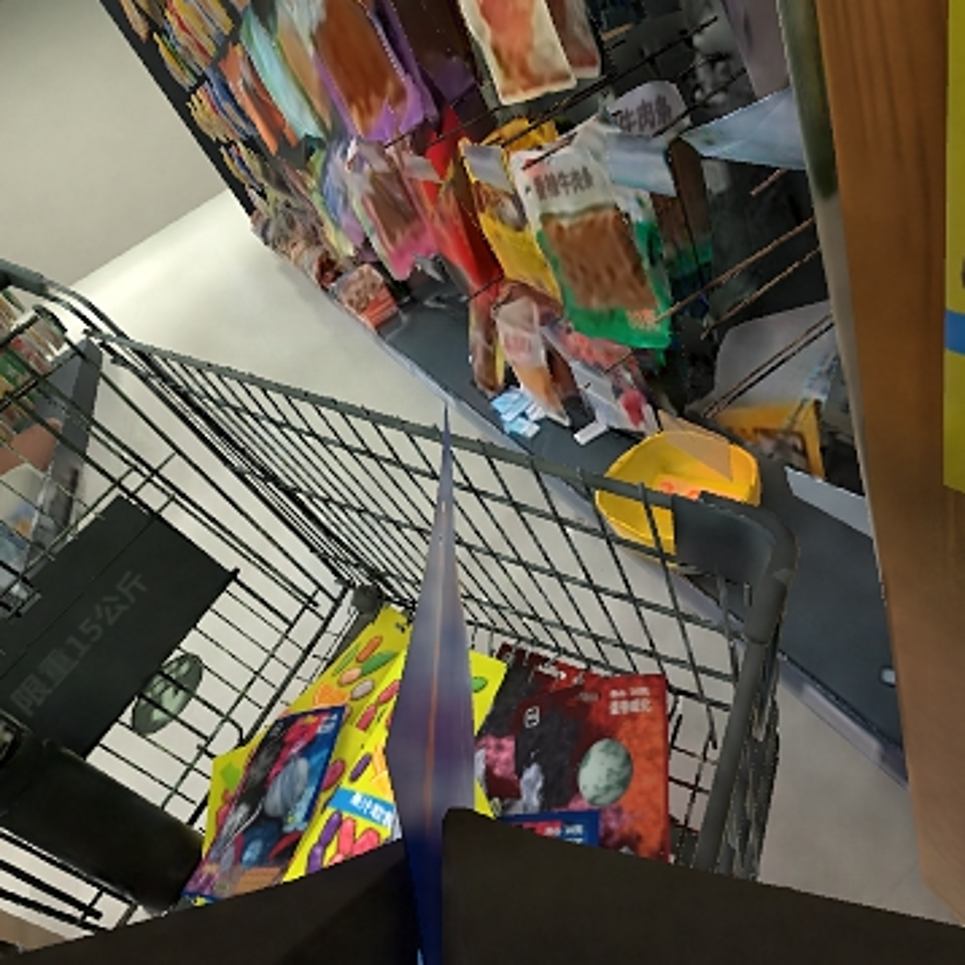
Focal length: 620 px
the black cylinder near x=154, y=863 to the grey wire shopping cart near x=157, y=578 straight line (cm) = 25.6
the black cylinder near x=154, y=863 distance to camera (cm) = 55.4
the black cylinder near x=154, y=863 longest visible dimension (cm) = 16.7
